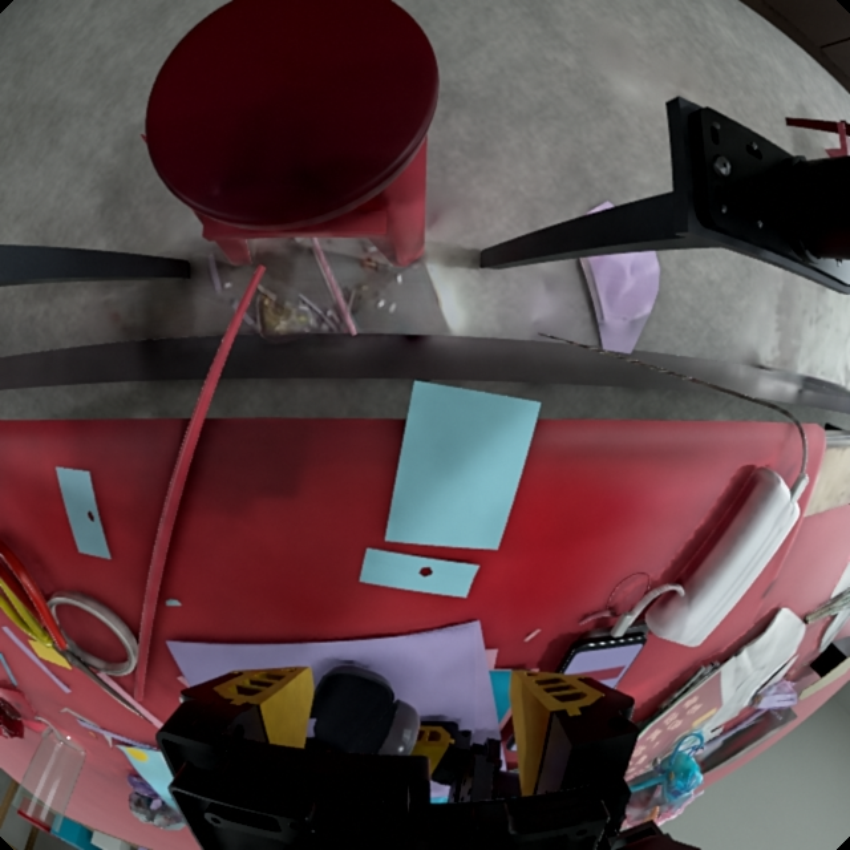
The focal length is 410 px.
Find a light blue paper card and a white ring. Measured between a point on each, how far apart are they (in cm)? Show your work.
Light blue paper card: at (434, 473), depth ≈ 19.9 cm
White ring: at (113, 624), depth ≈ 19.9 cm
Difference across the image ≈ 24.7 cm
Depth difference = 19.9 - 19.9 = 0.0 cm
Straight-line distance = sqrt(difference across the image^2 + depth difference^2) = sqrt(24.7^2 + 0.0^2) = 24.7 cm
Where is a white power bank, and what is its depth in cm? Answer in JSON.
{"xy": [729, 539], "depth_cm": 22.5}
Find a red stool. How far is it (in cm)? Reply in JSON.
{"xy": [274, 109], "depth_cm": 31.9}
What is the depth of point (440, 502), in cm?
20.4
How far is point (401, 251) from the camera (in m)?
0.726
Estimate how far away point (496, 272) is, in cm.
87.1
